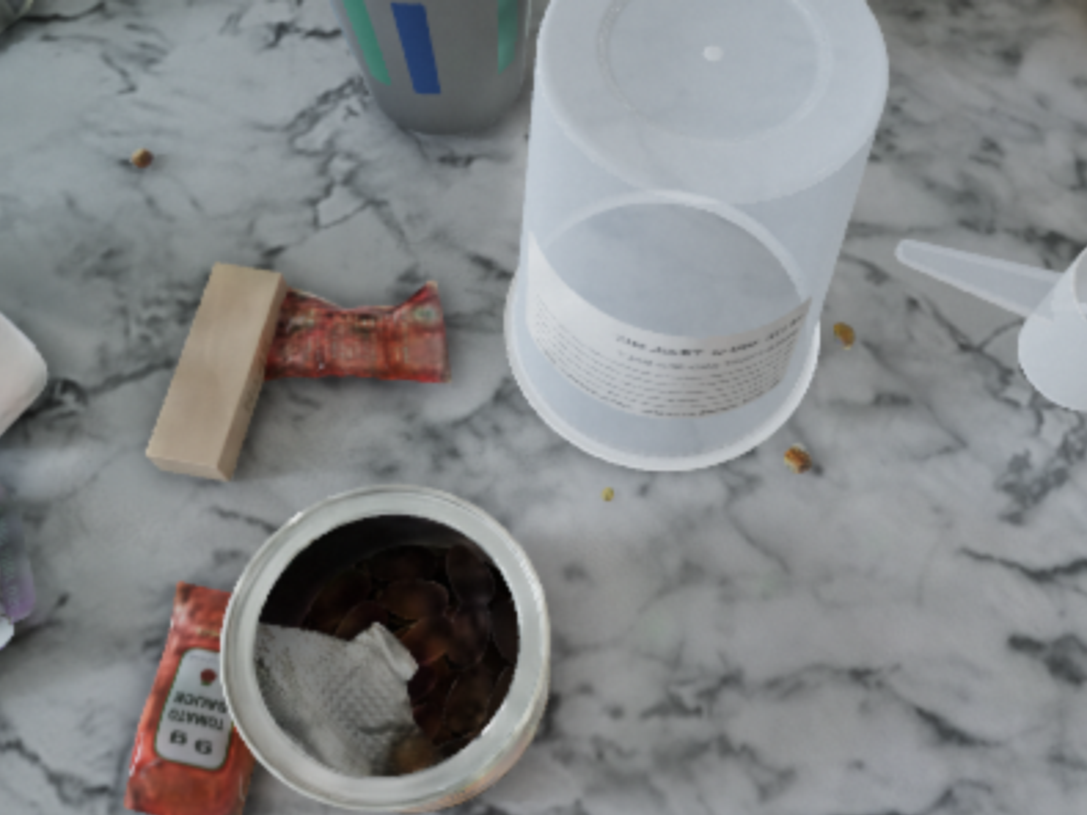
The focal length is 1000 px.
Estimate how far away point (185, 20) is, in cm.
41.7
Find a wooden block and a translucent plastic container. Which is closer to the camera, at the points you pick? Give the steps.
Wooden block: at (232, 364), depth ≈ 34.2 cm
Translucent plastic container: at (672, 103), depth ≈ 23.5 cm
Compare the depths: 23.5 < 34.2
Closer: translucent plastic container
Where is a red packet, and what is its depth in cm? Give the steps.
Location: (386, 342)
Edge pixels: (275, 331), (445, 331)
Size in pixels = 445 - 275 = 170 px
Real size ≈ 6.1 cm
Depth = focal length × real size / size in pixels = 1000 × 6.1 / 170 = 35.9 cm
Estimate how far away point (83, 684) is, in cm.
31.6
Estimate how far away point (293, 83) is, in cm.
40.6
